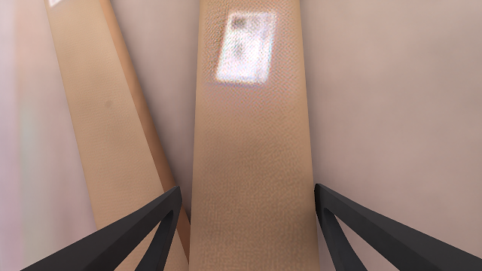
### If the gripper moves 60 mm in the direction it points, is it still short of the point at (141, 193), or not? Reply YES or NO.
NO

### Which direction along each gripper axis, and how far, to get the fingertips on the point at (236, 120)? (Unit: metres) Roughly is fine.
left: 0.01; up: 0.04; forward: 0.03

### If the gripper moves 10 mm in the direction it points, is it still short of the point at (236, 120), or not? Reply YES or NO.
YES

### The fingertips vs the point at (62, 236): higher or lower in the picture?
higher

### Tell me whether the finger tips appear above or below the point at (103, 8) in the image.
below

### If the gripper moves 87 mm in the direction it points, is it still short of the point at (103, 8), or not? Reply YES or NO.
YES

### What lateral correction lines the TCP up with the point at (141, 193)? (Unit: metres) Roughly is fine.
left: 0.09

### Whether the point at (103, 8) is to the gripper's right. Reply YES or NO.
NO

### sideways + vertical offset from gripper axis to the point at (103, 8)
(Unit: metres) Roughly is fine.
left: 0.16; up: 0.13

